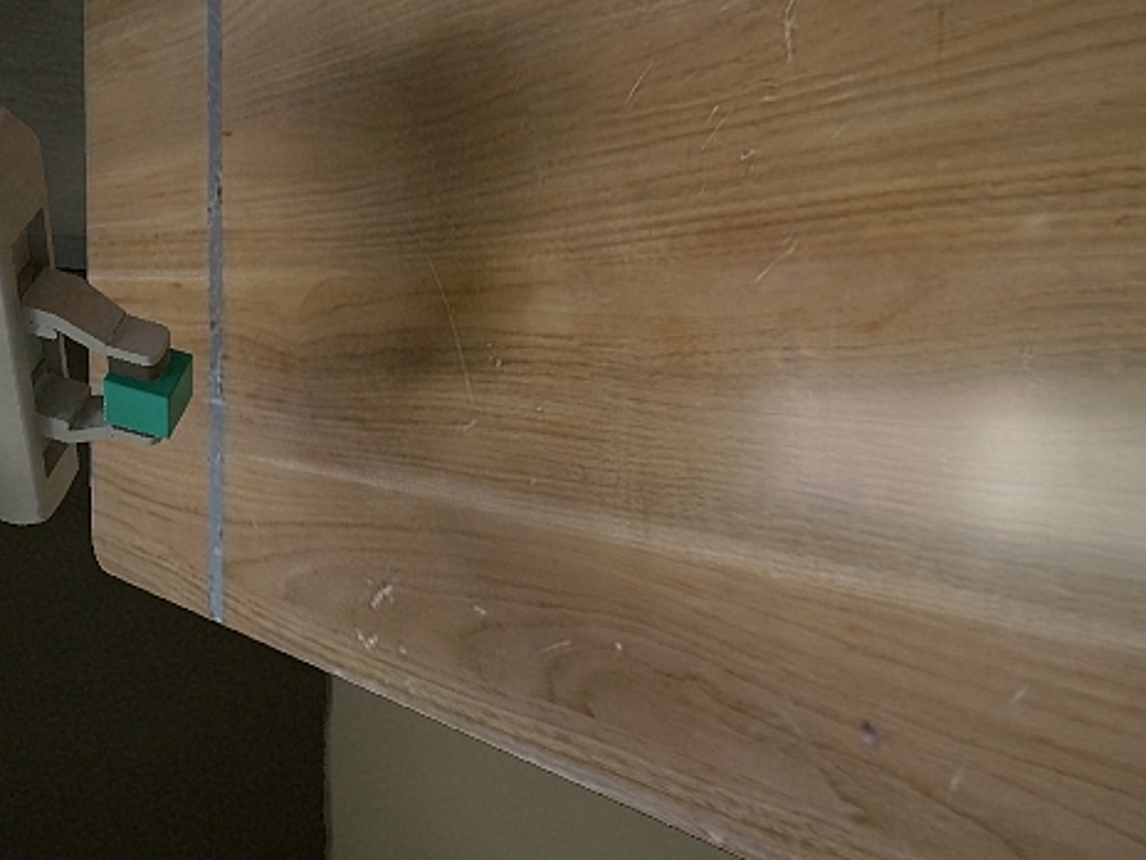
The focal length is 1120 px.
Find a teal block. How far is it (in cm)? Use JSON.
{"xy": [174, 399], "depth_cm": 42.6}
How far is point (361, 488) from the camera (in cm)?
59.2
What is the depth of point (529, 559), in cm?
49.6
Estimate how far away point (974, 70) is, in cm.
33.7
